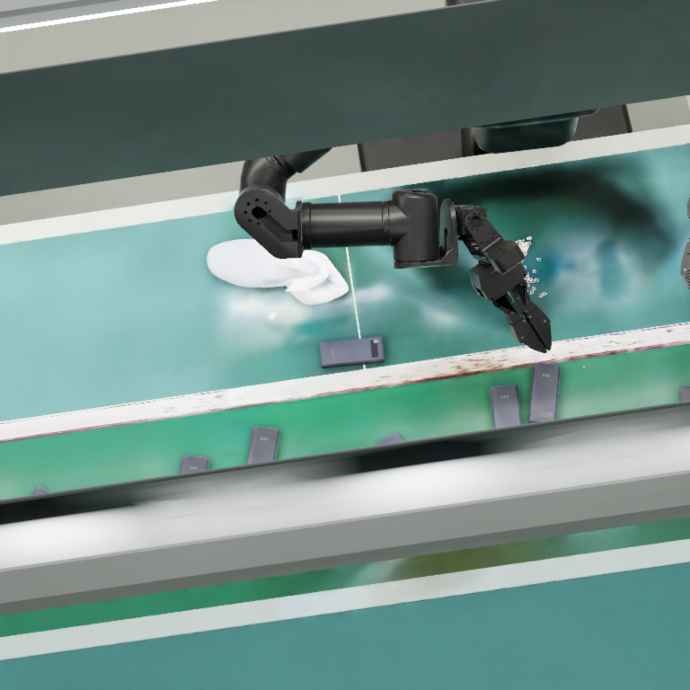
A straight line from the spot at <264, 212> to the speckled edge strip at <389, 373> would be 0.4 meters long.
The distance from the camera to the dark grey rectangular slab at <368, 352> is 3.3 meters.
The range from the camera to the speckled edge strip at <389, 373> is 3.3 meters.
